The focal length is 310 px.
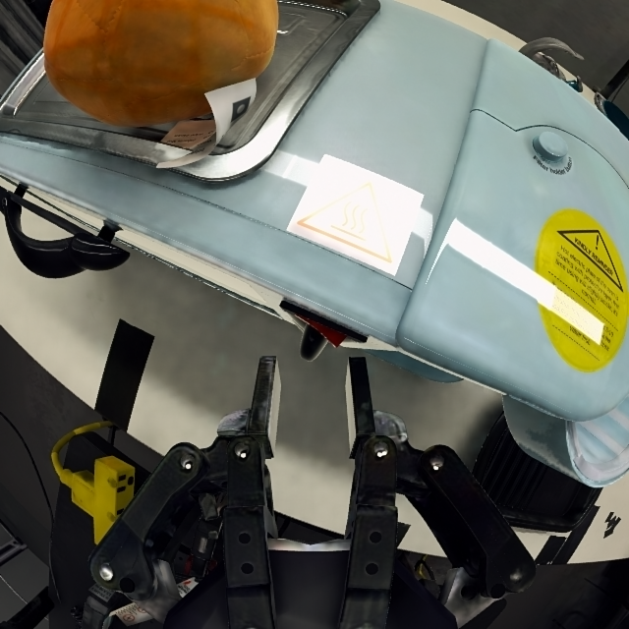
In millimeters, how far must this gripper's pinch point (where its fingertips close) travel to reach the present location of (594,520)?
549

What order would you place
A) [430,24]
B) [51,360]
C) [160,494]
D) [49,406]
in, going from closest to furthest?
[160,494] → [430,24] → [51,360] → [49,406]

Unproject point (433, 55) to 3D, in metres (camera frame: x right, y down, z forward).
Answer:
(0.055, -0.119, 0.100)

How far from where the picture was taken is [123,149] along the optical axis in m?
0.090

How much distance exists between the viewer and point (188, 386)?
28.3 cm

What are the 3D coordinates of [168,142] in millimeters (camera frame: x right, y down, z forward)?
(-53, -63, 93)

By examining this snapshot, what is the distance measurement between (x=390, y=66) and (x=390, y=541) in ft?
0.550

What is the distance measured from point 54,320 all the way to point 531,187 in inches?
17.70

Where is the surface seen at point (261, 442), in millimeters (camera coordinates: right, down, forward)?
(-18, 44, 99)

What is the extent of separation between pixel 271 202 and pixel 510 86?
0.124 metres

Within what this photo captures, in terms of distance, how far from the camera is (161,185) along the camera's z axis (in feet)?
0.301

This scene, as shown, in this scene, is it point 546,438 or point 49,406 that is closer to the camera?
point 546,438

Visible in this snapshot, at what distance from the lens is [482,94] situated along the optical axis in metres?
0.093

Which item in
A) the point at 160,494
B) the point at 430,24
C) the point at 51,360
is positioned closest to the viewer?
the point at 160,494

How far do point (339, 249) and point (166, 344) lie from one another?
0.841ft

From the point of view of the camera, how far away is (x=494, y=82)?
0.308ft

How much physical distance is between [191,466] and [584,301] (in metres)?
0.149

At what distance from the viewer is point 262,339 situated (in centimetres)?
28.9

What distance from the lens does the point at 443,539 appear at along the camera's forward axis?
80mm

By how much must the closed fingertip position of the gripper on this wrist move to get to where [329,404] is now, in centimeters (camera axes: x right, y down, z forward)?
(1.5, 6.0, 15.0)

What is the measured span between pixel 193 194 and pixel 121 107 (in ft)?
0.125

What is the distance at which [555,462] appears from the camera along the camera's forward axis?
10.8 cm

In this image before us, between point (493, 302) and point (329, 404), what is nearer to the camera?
point (493, 302)

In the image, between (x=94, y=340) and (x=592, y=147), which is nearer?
(x=592, y=147)

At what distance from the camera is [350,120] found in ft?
0.310

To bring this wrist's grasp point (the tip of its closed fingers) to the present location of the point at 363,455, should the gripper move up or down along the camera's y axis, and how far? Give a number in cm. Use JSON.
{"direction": "down", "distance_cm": 2.0}

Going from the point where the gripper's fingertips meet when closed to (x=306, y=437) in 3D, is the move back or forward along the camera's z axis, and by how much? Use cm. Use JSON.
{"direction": "forward", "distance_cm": 14.6}
